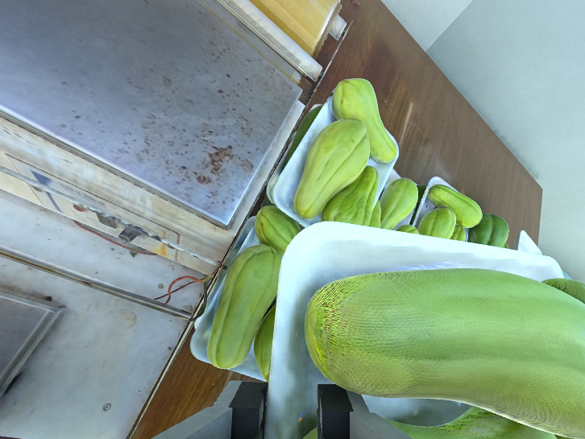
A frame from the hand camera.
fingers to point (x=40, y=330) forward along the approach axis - 13.4 centimetres
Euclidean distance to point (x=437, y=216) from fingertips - 40.2 centimetres
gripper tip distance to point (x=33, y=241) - 36.4 centimetres
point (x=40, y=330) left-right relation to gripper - Left
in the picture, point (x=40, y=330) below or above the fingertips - Above
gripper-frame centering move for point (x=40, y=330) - Left 28.0 centimetres, down 1.4 centimetres
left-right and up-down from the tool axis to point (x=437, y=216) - Right 25.8 centimetres, up 15.1 centimetres
